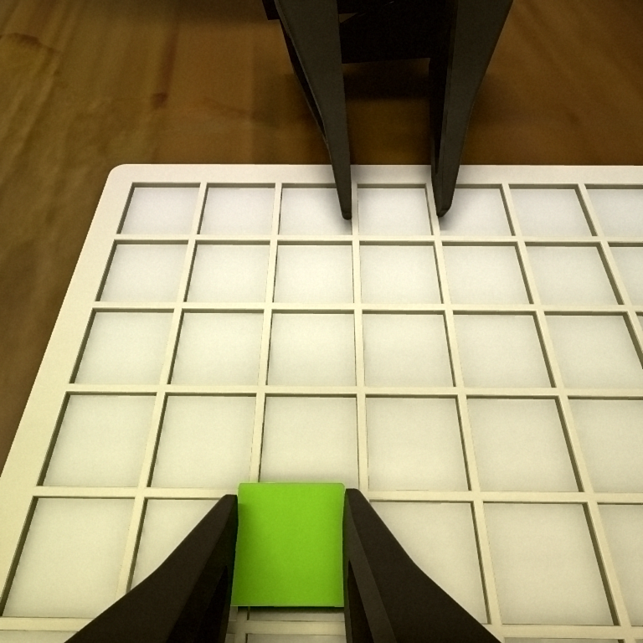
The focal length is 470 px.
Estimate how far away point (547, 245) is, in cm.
17.1
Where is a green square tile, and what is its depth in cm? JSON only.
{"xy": [302, 563], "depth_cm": 10.6}
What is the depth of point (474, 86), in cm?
15.0
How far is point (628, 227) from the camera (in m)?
0.176
